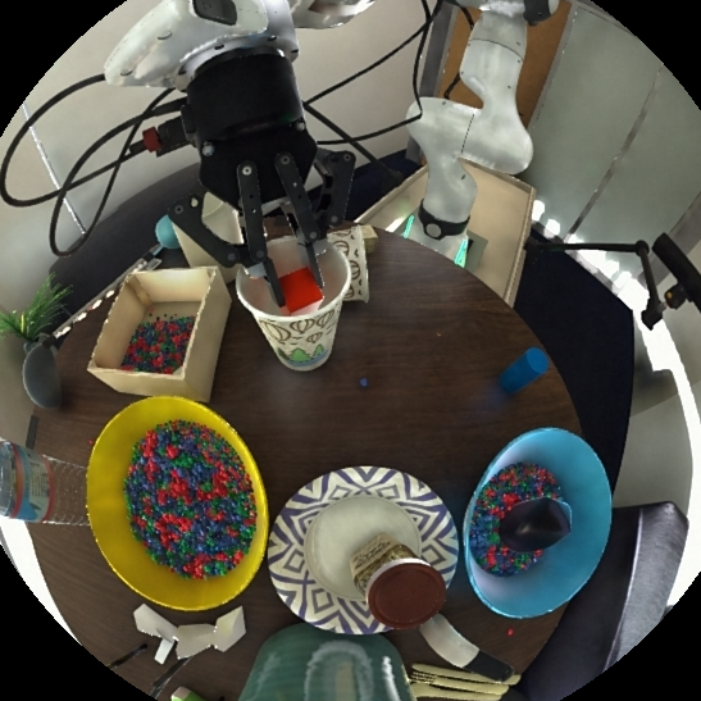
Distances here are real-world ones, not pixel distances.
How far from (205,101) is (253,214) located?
0.265 feet

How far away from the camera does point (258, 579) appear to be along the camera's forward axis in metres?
0.189

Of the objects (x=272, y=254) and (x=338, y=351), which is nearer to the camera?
(x=272, y=254)

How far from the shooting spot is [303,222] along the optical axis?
179 millimetres

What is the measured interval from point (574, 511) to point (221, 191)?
16.48 inches

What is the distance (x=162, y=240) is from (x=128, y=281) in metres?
0.105

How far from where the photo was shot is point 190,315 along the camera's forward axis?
0.308 meters

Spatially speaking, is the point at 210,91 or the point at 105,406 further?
the point at 105,406

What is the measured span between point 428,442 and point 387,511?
0.259 feet

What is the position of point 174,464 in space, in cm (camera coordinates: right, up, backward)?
(-16.1, -10.5, -21.2)

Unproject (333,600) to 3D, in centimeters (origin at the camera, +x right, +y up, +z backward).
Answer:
(-1.6, -21.2, -17.5)

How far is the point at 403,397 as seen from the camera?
284 mm

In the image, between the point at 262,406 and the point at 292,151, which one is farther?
the point at 262,406

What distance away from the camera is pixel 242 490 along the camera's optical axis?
0.636ft

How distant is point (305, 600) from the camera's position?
0.520 ft

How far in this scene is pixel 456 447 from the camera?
26.1 centimetres

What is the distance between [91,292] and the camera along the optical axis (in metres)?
0.835
